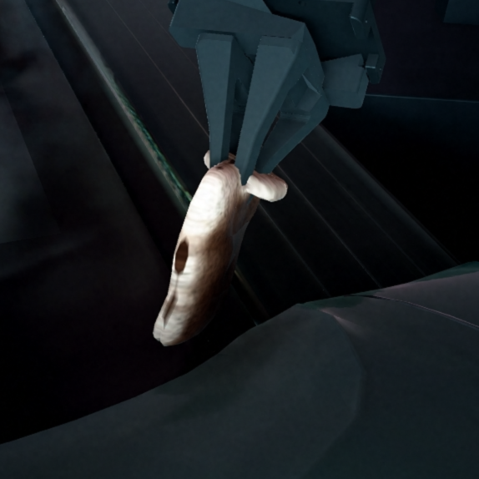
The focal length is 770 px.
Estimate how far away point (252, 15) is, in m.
0.370
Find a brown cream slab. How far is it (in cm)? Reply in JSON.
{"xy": [199, 289], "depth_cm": 35.9}
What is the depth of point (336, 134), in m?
0.841
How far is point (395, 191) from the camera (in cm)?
88.8
